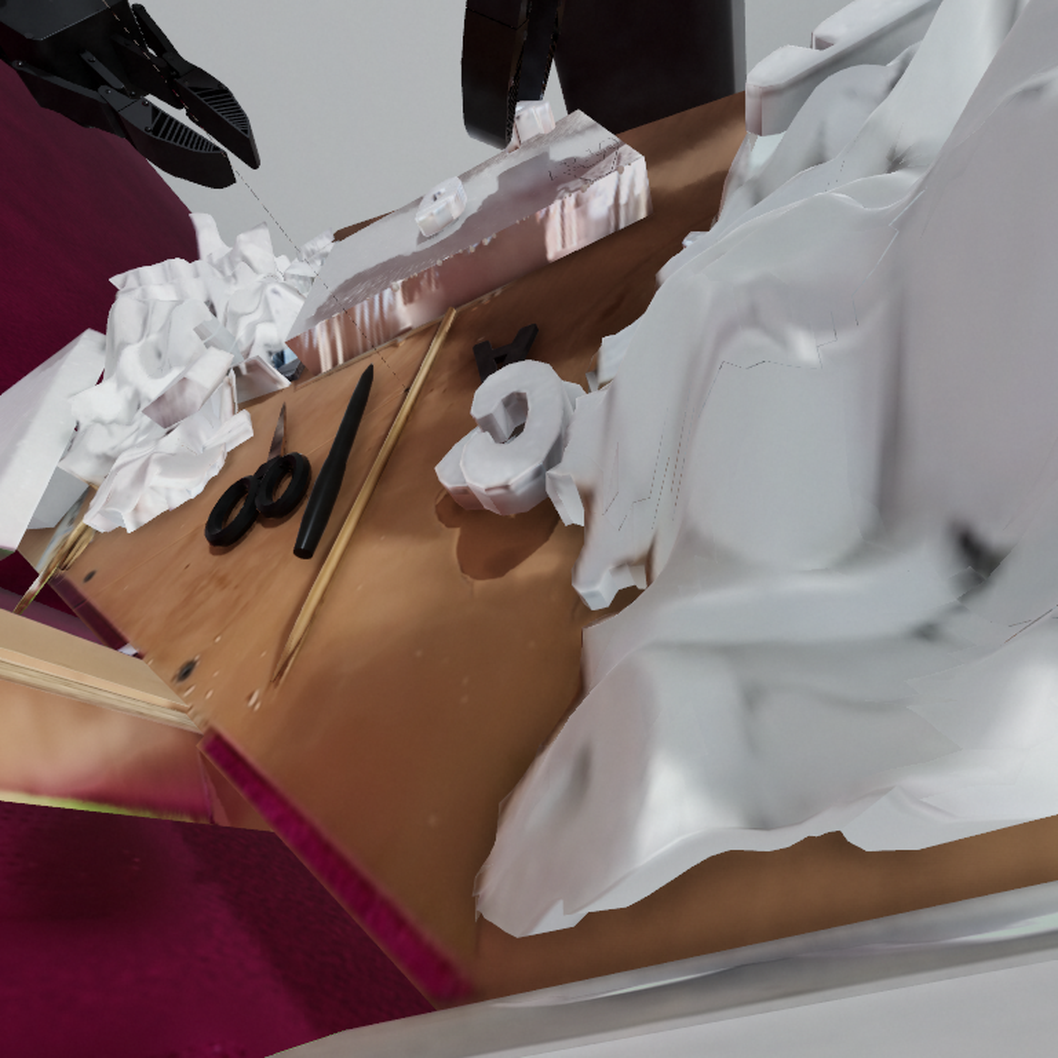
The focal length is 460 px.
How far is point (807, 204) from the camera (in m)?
0.098
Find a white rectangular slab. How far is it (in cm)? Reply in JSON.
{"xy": [379, 274], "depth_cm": 31.6}
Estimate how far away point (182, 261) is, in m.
0.394
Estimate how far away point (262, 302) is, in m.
0.364
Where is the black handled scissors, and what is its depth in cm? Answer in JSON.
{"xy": [276, 471], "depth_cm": 25.0}
